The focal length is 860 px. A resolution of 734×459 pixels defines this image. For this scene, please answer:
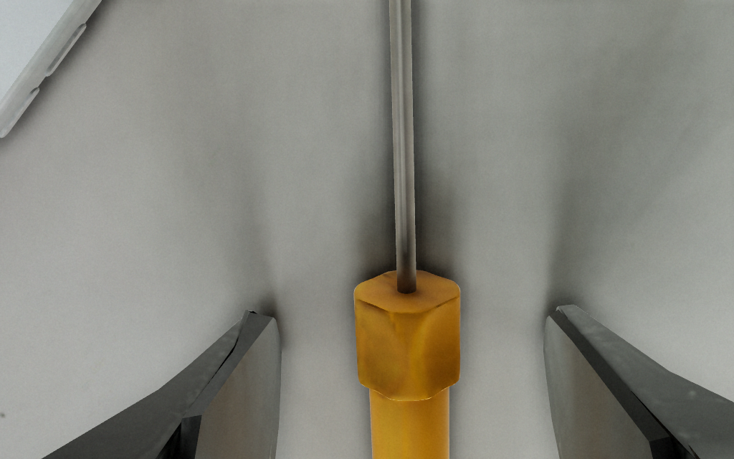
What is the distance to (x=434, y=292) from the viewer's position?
0.14 meters

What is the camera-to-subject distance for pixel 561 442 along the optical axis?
0.450 feet

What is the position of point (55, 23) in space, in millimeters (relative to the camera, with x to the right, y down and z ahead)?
(-46, -31, 128)

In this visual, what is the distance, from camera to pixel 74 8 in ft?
0.42

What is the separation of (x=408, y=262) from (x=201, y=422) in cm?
5.2

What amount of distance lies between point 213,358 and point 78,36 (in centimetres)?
5.4

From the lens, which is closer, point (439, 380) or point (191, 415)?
point (191, 415)

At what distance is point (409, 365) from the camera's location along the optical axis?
0.14 metres

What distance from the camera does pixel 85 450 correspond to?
0.09 metres

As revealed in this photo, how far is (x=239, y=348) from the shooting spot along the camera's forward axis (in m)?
0.12

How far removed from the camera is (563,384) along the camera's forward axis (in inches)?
5.27

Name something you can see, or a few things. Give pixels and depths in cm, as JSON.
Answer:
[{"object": "yellow screwdriver", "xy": [419, 330], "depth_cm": 13.4}]

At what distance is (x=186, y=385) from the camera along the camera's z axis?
110 millimetres

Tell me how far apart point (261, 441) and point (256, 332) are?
0.055 ft

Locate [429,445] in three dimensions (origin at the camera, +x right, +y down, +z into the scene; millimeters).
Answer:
(11, 36, 145)

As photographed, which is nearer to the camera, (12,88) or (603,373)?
(603,373)
